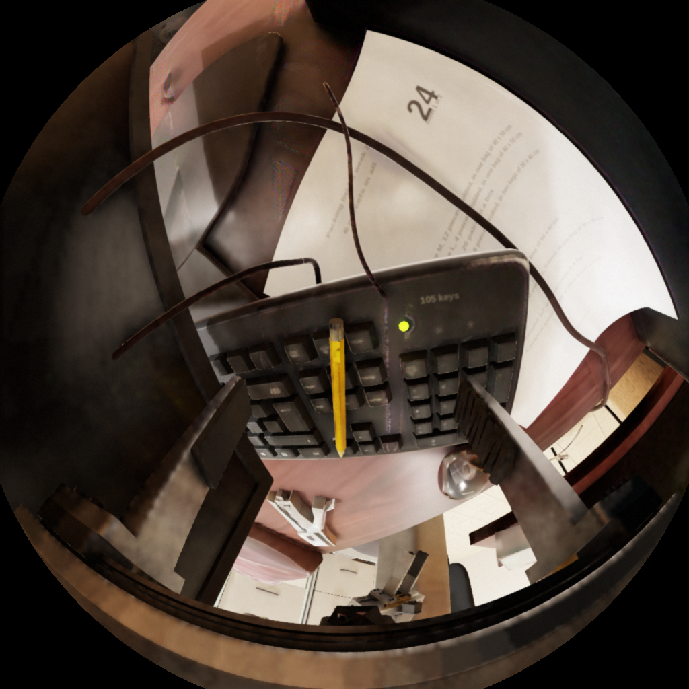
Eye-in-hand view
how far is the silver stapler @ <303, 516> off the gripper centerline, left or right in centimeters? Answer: left: 6.0
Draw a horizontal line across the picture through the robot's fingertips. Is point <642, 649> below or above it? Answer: below
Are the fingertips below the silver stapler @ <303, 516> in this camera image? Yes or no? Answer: no
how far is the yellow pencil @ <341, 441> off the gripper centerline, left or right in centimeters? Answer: left: 0.6
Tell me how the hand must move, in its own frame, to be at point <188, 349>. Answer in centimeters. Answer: left: 8.9; up: 1.6; forward: 1.8
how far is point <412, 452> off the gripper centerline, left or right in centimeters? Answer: right: 6.3
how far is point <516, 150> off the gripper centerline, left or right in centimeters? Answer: right: 10.2
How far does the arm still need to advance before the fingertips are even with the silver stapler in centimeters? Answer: 9.4
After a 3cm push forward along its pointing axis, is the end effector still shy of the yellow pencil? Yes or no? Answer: yes
